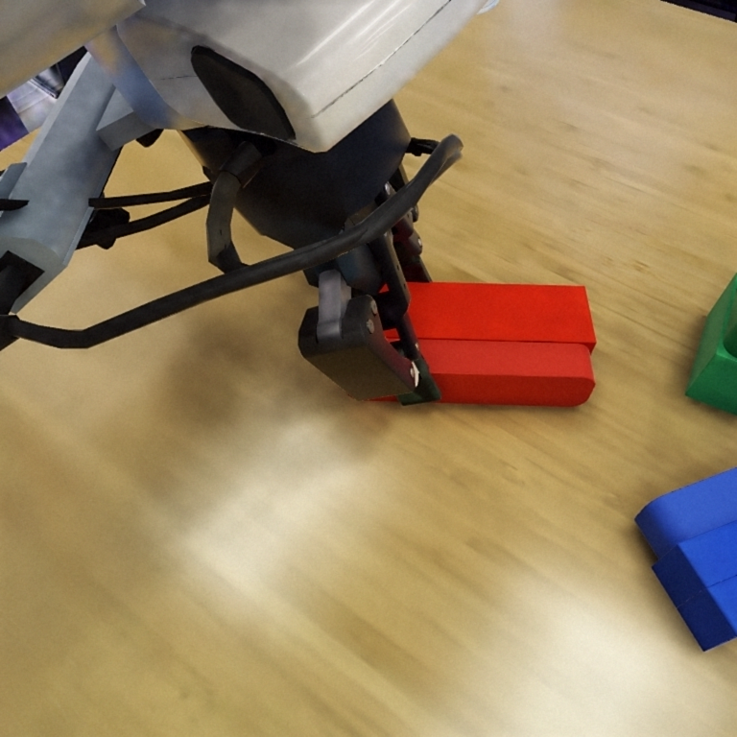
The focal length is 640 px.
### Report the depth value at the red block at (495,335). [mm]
Roughly 321 mm.

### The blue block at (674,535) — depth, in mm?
Roughly 267 mm.

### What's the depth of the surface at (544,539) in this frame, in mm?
Roughly 294 mm.

